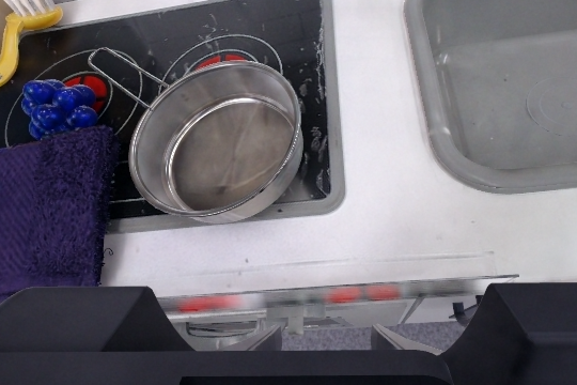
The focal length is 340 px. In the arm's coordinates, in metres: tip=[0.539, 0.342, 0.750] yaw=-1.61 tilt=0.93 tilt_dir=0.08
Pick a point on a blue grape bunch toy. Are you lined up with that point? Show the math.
Blue grape bunch toy: at (60, 104)
Spot straight below the gripper: (373, 343)
Gap right in the image ≈ -0.176 m
Gap up in the image ≈ 0.140 m
Image right, in the arm's axes = (cos(yaw), sin(yaw)) = (cos(-1.61), sin(-1.61)) = (-0.039, -0.999)
Image up, in the arm's axes = (-sin(yaw), cos(yaw)) = (0.999, -0.039)
Move = gap right * image right + gap up * image up = -0.176 * (-0.039, -0.999) + 0.140 * (0.999, -0.039) = (0.147, 0.170) m
New position = tip + move = (0.539, 0.342) + (0.147, 0.170) = (0.686, 0.512) m
Length of the move = sqrt(0.147^2 + 0.170^2) = 0.225 m
Lined up (within 0.02 m)? 0.225 >= 0.02, so no
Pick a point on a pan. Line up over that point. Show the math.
Pan: at (212, 121)
Spot straight below the gripper: (373, 343)
Gap right in the image ≈ -0.077 m
Gap up in the image ≈ 0.129 m
Image right, in the arm's axes = (cos(yaw), sin(yaw)) = (cos(-1.61), sin(-1.61)) = (-0.039, -0.999)
Image up, in the arm's axes = (-sin(yaw), cos(yaw)) = (0.999, -0.039)
Move = gap right * image right + gap up * image up = -0.077 * (-0.039, -0.999) + 0.129 * (0.999, -0.039) = (0.132, 0.072) m
New position = tip + move = (0.539, 0.342) + (0.132, 0.072) = (0.671, 0.414) m
Length of the move = sqrt(0.132^2 + 0.072^2) = 0.150 m
Lined up already (within 0.02 m)? 0.150 >= 0.02, so no
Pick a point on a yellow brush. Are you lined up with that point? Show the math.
Yellow brush: at (43, 15)
Spot straight below the gripper: (373, 343)
Gap right in the image ≈ -0.239 m
Gap up in the image ≈ 0.247 m
Image right, in the arm's axes = (cos(yaw), sin(yaw)) = (cos(-1.61), sin(-1.61)) = (-0.039, -0.999)
Image up, in the arm's axes = (-sin(yaw), cos(yaw)) = (0.999, -0.039)
Move = gap right * image right + gap up * image up = -0.239 * (-0.039, -0.999) + 0.247 * (0.999, -0.039) = (0.256, 0.229) m
New position = tip + move = (0.539, 0.342) + (0.256, 0.229) = (0.795, 0.571) m
Length of the move = sqrt(0.256^2 + 0.229^2) = 0.343 m
Lined up (within 0.02 m)? 0.343 >= 0.02, so no
